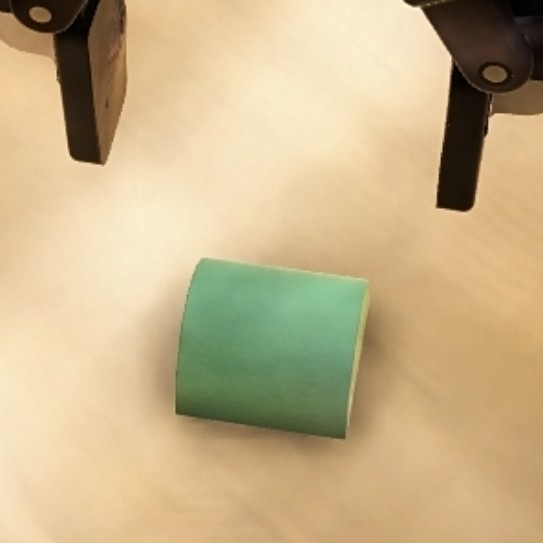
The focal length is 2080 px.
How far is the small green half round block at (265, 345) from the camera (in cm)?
43.0
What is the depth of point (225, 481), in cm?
42.5
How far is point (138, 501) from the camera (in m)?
0.42
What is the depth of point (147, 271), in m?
0.46
